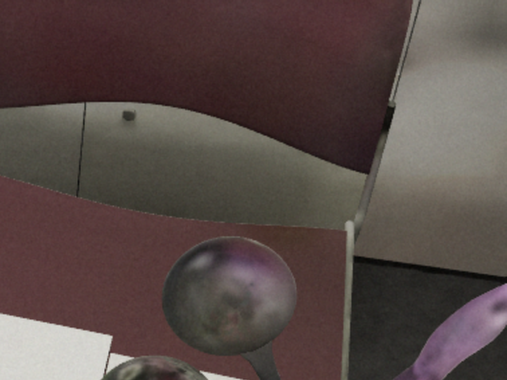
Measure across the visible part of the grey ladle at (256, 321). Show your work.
Real size ≈ 7.2 cm
Endpoints: (225, 355), (294, 280)
Apparent size = √((294 - 225)² + (355 - 280)²) = 102 px
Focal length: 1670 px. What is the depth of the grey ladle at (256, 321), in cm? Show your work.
Depth = focal length × real size / apparent size = 1670 × 7.2 / 102 = 117.9 cm
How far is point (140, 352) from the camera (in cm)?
177.8
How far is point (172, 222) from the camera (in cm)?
193.1
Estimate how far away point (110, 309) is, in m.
1.82
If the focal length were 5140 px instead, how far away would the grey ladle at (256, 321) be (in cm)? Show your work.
Depth = focal length × real size / apparent size = 5140 × 7.2 / 102 = 362.8 cm
